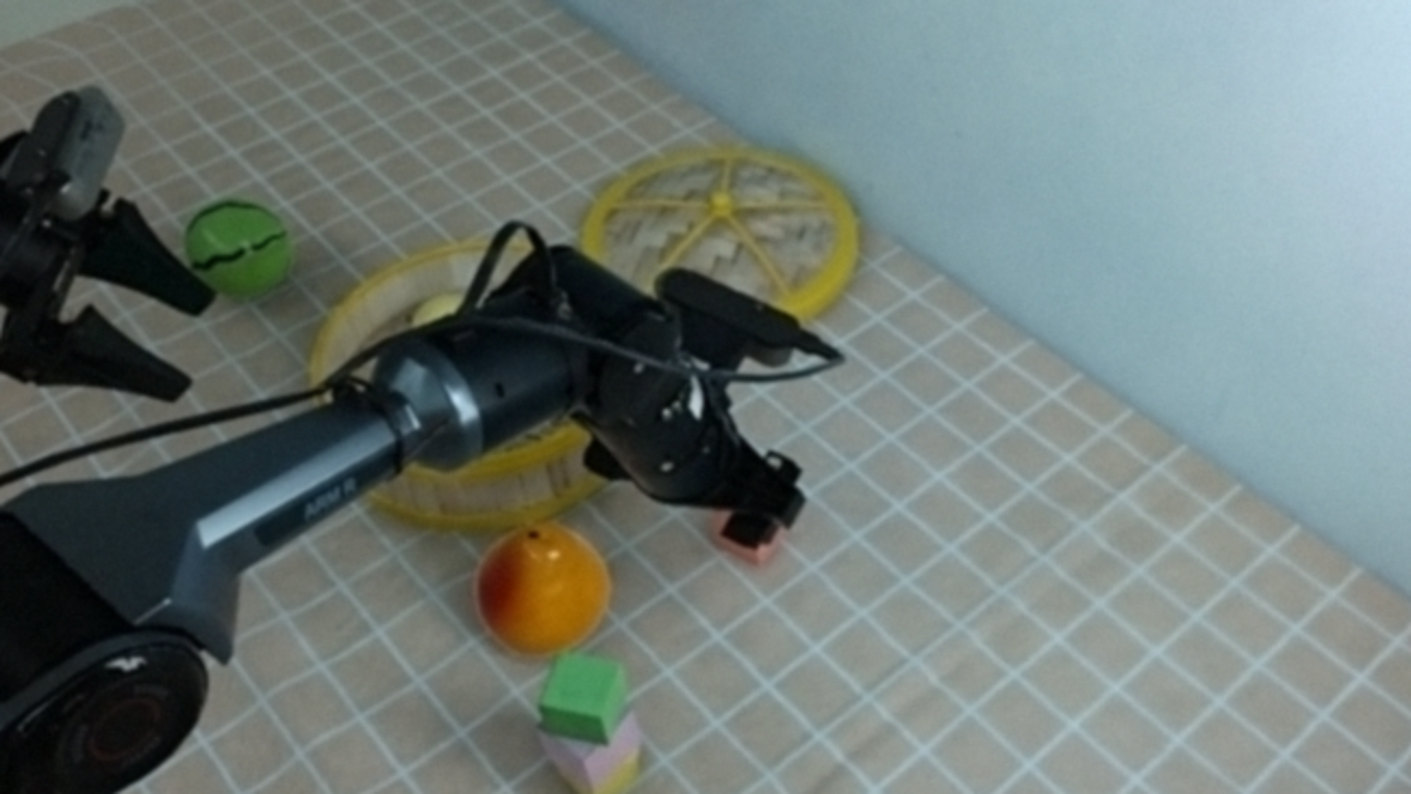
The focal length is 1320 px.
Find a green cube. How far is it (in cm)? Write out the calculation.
Pixel: (592, 712)
Edge pixels: (574, 739), (591, 657)
Apparent span = √((591 - 574)² + (739 - 657)²) = 84 px
Actual span ≈ 4.4 cm
Depth = focal length × actual span / apparent span = 1320 × 4.4 / 84 = 69.1 cm
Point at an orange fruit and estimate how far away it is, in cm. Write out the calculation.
Pixel: (538, 603)
Edge pixels: (493, 637), (589, 541)
Apparent span = √((589 - 493)² + (637 - 541)²) = 136 px
Actual span ≈ 7.9 cm
Depth = focal length × actual span / apparent span = 1320 × 7.9 / 136 = 76.7 cm
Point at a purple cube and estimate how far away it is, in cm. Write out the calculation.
Pixel: (588, 773)
Edge pixels: (550, 760), (640, 743)
Apparent span = √((640 - 550)² + (760 - 743)²) = 92 px
Actual span ≈ 5.0 cm
Depth = focal length × actual span / apparent span = 1320 × 5.0 / 92 = 71.7 cm
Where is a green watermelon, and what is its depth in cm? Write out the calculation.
Pixel: (216, 251)
Edge pixels: (239, 198), (239, 298)
Apparent span = 298 - 198 = 100 px
Actual span ≈ 7.4 cm
Depth = focal length × actual span / apparent span = 1320 × 7.4 / 100 = 97.7 cm
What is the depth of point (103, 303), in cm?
101.8
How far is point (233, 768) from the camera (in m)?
0.762
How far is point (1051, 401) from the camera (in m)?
0.951
